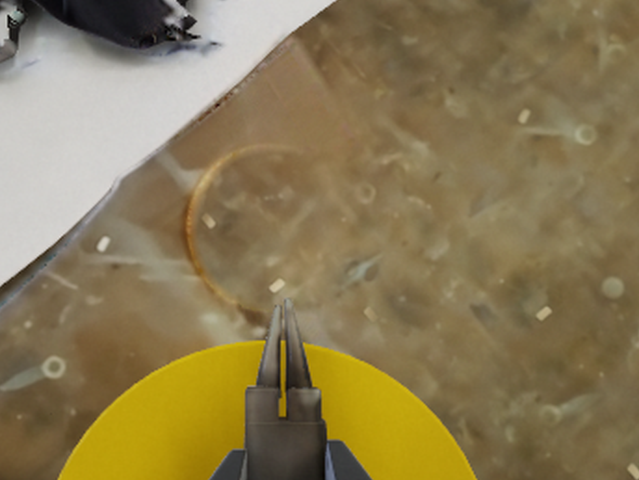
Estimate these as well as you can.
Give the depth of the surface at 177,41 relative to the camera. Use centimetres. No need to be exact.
29 cm
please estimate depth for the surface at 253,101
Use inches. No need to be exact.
11 in
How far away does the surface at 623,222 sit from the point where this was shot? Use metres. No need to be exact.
0.29 m
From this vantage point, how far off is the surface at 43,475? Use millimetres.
242 mm
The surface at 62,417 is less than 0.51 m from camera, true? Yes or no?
yes
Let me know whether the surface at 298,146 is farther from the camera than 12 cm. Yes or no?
yes
